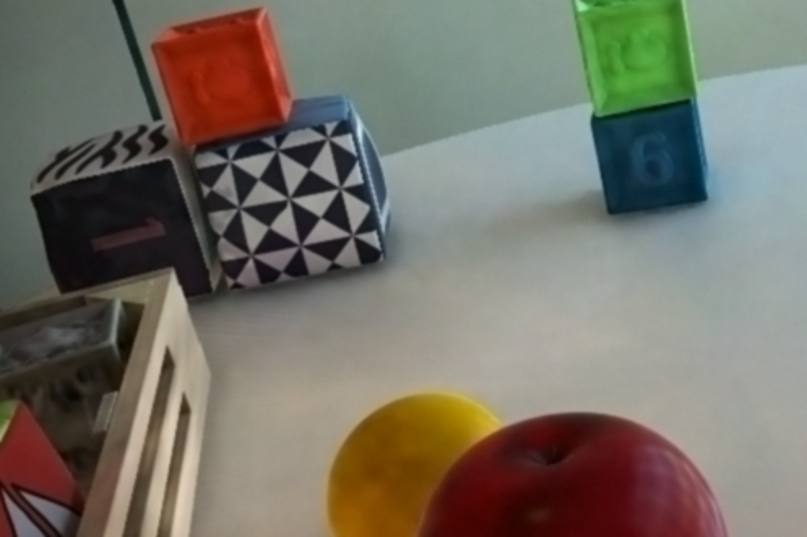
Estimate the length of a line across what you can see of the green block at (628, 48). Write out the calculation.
Actual size ≈ 5.4 cm
Opposite edges: (583, 57), (689, 37)
Size in pixels = √((689 - 583)² + (57 - 37)²) = 108 px
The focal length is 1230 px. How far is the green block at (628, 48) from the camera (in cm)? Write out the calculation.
Depth = focal length × actual size / size in pixels = 1230 × 5.4 / 108 = 61.5 cm
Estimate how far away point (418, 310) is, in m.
0.586
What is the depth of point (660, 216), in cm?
64.2
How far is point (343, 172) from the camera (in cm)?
63.5
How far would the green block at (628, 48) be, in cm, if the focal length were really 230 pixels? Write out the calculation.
Depth = focal length × actual size / size in pixels = 230 × 5.4 / 108 = 11.5 cm
